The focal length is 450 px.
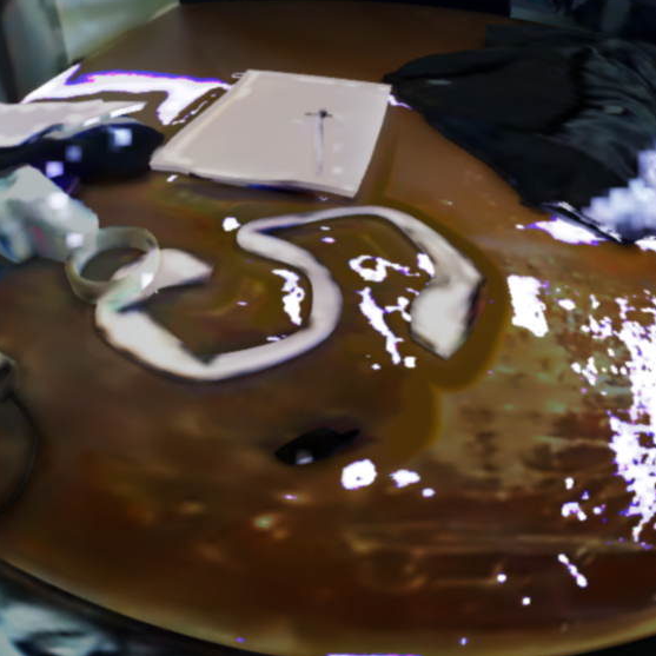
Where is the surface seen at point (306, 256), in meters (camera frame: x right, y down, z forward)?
(-0.021, -0.071, 0.442)

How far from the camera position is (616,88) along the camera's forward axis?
1.807 feet

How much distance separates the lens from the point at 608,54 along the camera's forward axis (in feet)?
2.031

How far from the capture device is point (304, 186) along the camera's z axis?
0.531 metres

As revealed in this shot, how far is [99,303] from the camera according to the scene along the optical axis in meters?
0.381

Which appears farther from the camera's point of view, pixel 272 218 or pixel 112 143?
pixel 112 143

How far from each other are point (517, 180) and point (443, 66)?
0.392m

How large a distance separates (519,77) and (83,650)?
3.199ft

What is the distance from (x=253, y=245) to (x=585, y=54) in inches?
27.99

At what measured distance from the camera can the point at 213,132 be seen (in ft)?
1.952

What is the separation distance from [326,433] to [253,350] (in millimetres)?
102

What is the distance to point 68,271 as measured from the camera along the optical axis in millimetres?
380

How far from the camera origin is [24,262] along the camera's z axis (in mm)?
415

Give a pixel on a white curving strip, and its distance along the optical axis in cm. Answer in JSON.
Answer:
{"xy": [436, 316], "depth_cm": 40.4}

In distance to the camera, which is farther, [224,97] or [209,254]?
[224,97]

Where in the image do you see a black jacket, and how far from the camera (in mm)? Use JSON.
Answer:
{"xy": [607, 169], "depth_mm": 484}

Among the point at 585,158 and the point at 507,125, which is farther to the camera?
the point at 507,125

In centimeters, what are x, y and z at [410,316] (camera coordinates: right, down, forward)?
(7.3, -0.9, 40.0)

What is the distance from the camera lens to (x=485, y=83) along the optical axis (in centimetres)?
67.7
